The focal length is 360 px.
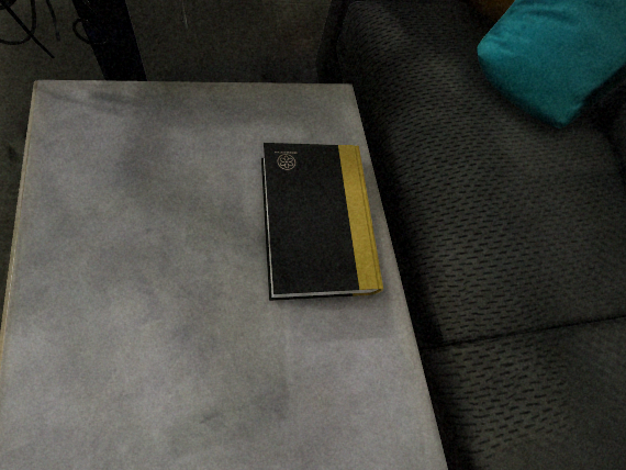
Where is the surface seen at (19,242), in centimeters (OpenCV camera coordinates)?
(-40.4, 1.0, 48.8)

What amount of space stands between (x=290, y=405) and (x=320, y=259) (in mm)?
199

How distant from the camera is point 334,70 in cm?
111.6

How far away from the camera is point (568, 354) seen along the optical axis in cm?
68.1

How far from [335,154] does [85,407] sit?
0.488 meters

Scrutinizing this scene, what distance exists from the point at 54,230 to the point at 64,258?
0.047 m

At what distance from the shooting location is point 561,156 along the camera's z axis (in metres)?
0.786

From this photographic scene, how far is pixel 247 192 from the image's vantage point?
1.924ft

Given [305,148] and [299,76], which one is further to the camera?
[299,76]

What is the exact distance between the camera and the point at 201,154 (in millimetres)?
595

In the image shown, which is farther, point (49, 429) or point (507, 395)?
point (507, 395)

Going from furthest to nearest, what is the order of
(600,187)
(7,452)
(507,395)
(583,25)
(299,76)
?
(299,76)
(600,187)
(583,25)
(507,395)
(7,452)

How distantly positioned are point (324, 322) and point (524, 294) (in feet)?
1.348

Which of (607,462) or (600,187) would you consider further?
(600,187)

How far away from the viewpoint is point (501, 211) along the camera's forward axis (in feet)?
2.368

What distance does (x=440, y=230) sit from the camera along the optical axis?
2.263 feet

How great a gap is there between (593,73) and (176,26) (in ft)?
4.013

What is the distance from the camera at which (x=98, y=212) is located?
0.525 m

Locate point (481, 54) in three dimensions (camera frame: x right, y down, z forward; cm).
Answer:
(33.3, -35.8, 72.9)

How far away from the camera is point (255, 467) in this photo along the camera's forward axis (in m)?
0.453

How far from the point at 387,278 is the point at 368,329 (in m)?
0.088

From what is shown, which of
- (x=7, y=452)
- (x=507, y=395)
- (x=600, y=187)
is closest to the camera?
(x=7, y=452)

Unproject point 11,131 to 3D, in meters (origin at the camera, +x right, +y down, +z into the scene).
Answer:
(-0.849, -0.292, 0.997)
